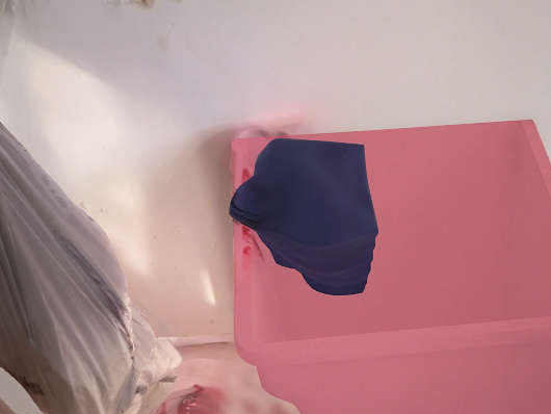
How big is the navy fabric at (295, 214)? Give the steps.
True size ≈ 14.1 cm
Edge pixels: (228, 208), (377, 222)
Size in pixels = sqrt((377 - 228)^2 + (222 - 208)^2) = 150 px
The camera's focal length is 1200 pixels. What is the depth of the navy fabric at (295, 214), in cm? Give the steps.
Distance from the camera = focal length * true size / size in pixels = 1200 * 14.1 / 150 = 112.8 cm
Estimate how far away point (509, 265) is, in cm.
138.0
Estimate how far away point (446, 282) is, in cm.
139.6
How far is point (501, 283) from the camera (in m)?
1.403
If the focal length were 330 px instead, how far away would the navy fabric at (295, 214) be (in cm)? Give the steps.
Distance from the camera = focal length * true size / size in pixels = 330 * 14.1 / 150 = 31.0 cm
